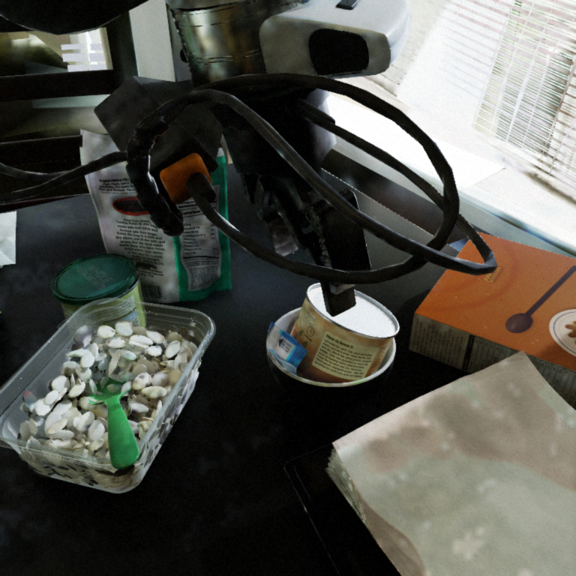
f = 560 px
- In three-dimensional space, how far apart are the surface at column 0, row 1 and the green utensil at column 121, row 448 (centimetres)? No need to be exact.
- ~28 cm
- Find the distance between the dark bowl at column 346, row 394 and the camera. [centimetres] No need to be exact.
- 46 cm from the camera.
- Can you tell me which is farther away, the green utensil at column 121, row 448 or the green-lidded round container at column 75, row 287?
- The green-lidded round container.
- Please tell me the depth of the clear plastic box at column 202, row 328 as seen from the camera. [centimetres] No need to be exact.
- 52 cm or so.
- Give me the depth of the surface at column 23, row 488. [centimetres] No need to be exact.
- 45 cm.
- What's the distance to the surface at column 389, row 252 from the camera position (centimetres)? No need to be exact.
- Roughly 76 cm from the viewpoint.
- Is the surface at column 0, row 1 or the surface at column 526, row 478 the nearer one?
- That would be the surface at column 0, row 1.
